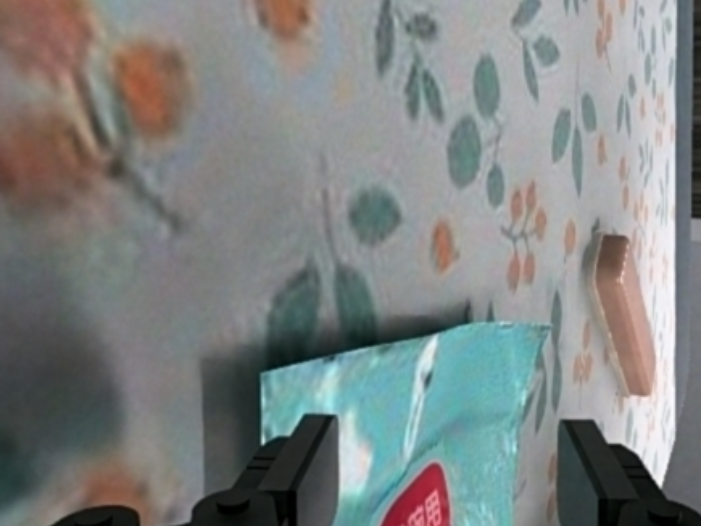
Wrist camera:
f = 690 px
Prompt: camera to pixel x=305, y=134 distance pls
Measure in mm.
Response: 197

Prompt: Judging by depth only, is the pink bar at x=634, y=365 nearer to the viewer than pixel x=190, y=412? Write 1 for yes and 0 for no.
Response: 0

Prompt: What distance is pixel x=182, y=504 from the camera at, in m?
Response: 0.171

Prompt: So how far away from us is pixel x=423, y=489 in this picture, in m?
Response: 0.256

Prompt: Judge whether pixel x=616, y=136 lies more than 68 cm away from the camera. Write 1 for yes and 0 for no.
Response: 0

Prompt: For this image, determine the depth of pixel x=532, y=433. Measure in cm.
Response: 38.9

